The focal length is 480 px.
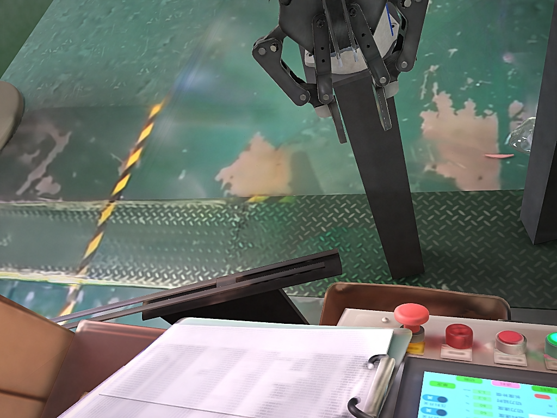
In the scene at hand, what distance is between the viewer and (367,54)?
1.188ft

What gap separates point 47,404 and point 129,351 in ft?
0.694

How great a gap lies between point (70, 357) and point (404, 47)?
1.045 m

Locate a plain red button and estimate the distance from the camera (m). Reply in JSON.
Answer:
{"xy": [508, 337], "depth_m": 0.511}

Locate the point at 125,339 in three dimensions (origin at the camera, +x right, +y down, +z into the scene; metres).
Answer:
(-0.344, 0.294, 1.083)

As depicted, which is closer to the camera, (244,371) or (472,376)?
(472,376)

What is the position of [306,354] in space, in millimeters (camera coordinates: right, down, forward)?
(31, 160, 530)

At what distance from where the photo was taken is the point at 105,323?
1.124 meters

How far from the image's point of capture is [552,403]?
0.417 metres

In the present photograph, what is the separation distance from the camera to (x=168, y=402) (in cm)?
50.0

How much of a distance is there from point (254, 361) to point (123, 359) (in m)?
0.629

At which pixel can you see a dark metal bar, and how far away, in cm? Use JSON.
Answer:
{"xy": [286, 273], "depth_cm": 108.9}

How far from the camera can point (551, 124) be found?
118.6 centimetres

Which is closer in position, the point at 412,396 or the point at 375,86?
the point at 375,86

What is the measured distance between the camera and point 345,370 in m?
0.489

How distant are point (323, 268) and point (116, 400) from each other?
644 mm

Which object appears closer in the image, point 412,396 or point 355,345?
point 412,396

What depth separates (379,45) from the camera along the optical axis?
85.8 cm

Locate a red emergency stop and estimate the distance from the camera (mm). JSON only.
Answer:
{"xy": [407, 314], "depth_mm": 537}

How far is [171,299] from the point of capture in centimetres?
114.5
